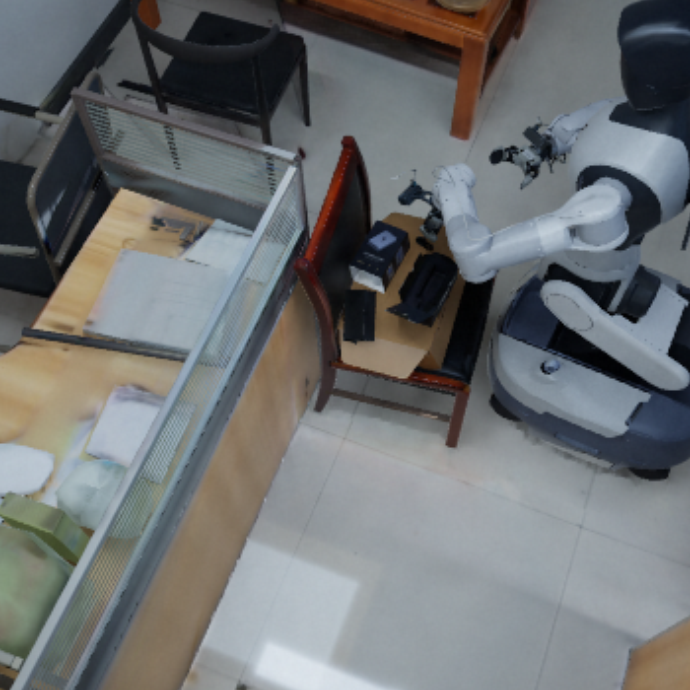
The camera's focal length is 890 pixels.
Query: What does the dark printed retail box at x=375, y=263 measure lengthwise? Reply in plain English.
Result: The span of the dark printed retail box at x=375, y=263 along its longest direction is 0.19 metres.
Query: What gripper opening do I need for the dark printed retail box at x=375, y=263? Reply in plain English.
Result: Measured across, the dark printed retail box at x=375, y=263 comes to 0.12 metres.
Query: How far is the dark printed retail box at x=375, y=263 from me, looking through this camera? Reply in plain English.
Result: The dark printed retail box at x=375, y=263 has a depth from the camera of 2.50 metres.
